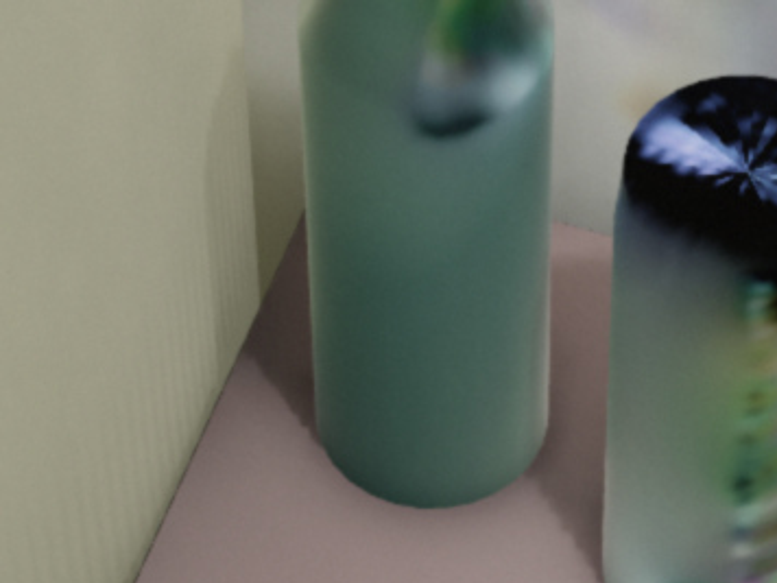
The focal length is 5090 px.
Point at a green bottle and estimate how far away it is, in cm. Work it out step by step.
Pixel: (441, 267)
Endpoints: (308, 254), (549, 254)
Size in pixels = 549 - 308 = 241 px
Real size ~ 7.0 cm
Distance from the camera = focal length * real size / size in pixels = 5090 * 7.0 / 241 = 147.8 cm
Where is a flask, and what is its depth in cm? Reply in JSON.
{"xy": [719, 577], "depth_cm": 149.7}
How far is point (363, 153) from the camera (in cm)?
141.9
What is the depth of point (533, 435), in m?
1.56
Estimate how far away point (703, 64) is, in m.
1.56
